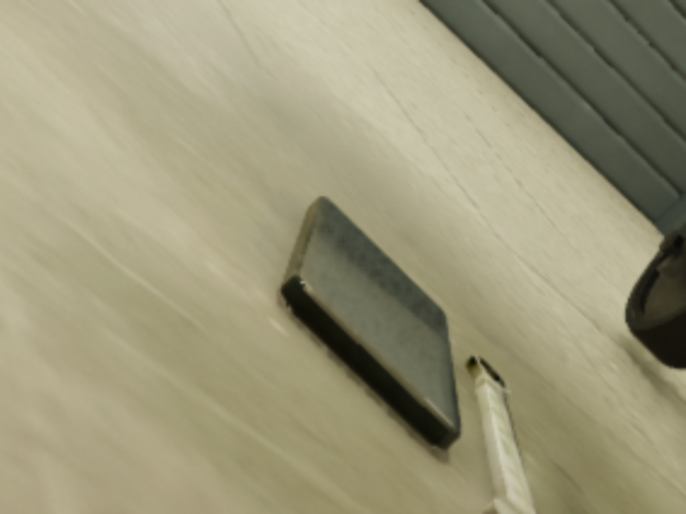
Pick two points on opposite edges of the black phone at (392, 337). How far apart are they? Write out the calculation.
Actual size ≈ 8.2 cm
Edge pixels: (295, 240), (457, 402)
Size in the image = √((457 − 295)² + (402 − 240)²) = 229 px
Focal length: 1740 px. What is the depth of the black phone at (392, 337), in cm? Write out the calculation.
Distance = focal length × actual size / size in the image = 1740 × 8.2 / 229 = 62.3 cm
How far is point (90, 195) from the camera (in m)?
0.50
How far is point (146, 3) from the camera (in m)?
0.83
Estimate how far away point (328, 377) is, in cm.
55.2
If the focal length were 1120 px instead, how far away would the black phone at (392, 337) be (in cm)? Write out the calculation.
Distance = focal length × actual size / size in the image = 1120 × 8.2 / 229 = 40.1 cm
